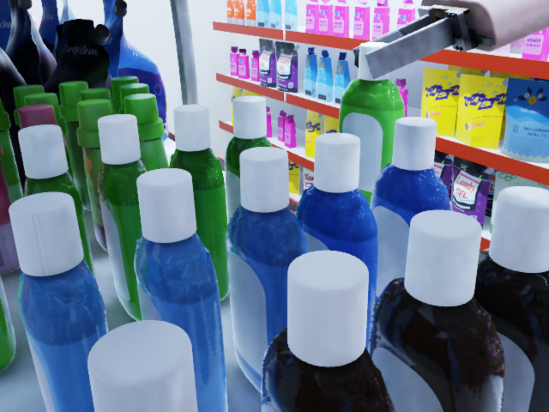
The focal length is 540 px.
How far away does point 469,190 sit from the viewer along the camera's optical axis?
208.8cm

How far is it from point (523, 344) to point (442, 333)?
0.195ft

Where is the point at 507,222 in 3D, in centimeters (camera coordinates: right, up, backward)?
(11.1, -0.8, -25.6)

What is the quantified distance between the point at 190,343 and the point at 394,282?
135mm

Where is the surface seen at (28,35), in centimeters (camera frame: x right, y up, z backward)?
(-39.8, 27.5, -86.7)

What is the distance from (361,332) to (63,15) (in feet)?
3.798

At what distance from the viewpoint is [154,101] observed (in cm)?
57.2

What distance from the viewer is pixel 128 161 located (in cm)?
42.4

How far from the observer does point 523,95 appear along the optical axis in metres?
1.834

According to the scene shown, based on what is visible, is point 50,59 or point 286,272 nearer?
point 286,272

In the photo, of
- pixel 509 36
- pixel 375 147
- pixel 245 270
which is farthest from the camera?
pixel 375 147

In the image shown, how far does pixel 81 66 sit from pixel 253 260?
0.538 m

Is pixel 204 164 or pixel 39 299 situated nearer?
pixel 39 299

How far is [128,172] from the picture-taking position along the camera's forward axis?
420 millimetres

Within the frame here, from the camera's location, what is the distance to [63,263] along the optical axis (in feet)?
0.870

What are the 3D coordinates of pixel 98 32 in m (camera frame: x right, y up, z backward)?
(-0.230, 0.227, -0.700)

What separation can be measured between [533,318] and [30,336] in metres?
0.245

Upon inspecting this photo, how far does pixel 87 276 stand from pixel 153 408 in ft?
0.472

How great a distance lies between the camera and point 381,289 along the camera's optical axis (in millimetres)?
446

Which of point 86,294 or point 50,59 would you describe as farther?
point 50,59

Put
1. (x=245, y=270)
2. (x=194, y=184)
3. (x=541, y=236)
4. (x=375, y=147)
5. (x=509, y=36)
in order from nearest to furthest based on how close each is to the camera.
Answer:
(x=541, y=236) < (x=245, y=270) < (x=194, y=184) < (x=509, y=36) < (x=375, y=147)

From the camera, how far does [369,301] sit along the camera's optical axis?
0.372 metres

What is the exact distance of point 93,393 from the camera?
0.153 meters
